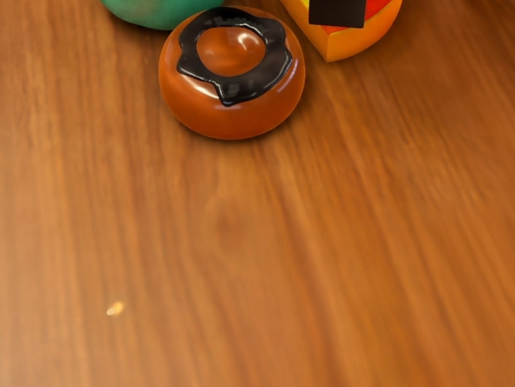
Input: how wide would u say the brown round toy donut at (208, 66) is
(Unit: metres) Digits only.
Output: 0.059
Input: How far is the brown round toy donut at (208, 66) from me, looking through this camera? (Unit: metres) Digits only.
Output: 0.321
